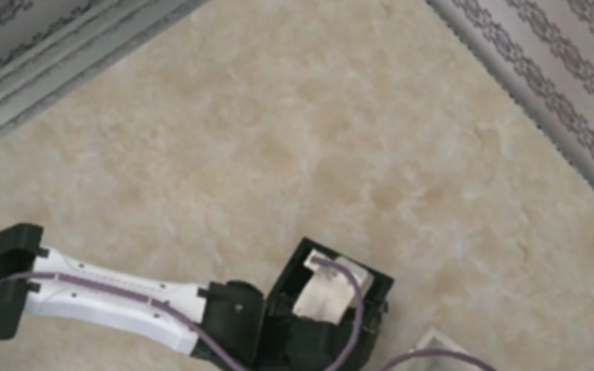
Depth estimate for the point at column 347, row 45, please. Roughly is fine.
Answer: 11 feet
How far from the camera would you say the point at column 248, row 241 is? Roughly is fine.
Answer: 11 feet
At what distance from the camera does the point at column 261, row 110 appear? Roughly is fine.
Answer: 11 feet
